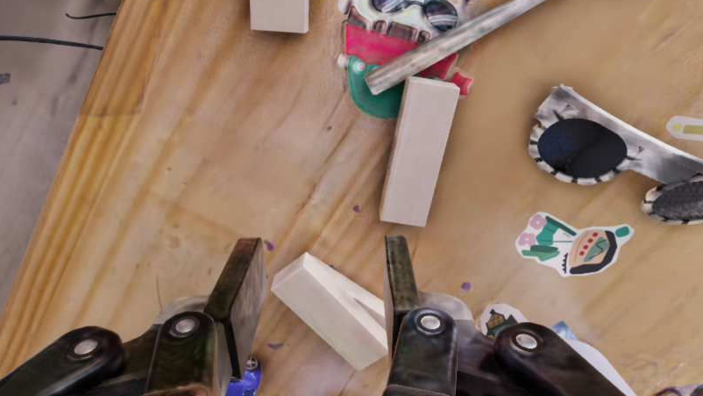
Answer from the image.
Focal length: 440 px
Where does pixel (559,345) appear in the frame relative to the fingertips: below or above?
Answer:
In the frame, pixel (559,345) is below the fingertips.
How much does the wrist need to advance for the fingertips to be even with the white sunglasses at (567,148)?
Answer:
Approximately 9.2 cm.
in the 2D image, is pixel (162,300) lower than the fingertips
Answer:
Yes.
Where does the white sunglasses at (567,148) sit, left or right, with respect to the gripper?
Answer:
Right, judging by the image.
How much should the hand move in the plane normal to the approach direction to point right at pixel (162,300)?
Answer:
Go 11.1 cm left and 9.8 cm down.
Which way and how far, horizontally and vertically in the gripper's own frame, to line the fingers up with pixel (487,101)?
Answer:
Shift 7.8 cm right and 2.8 cm up.
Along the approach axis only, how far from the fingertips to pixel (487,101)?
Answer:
10.5 cm.
